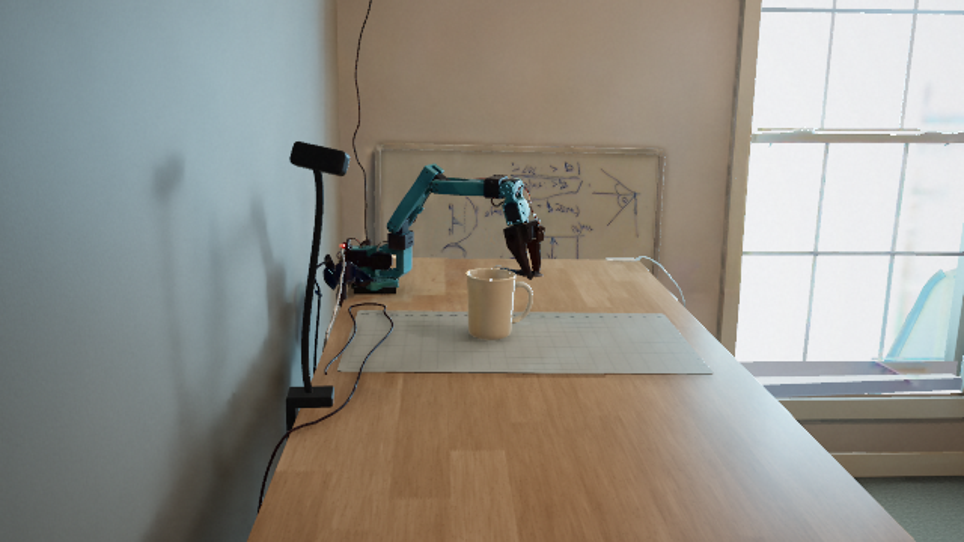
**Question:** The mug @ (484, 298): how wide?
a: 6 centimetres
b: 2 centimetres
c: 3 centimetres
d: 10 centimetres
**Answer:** d

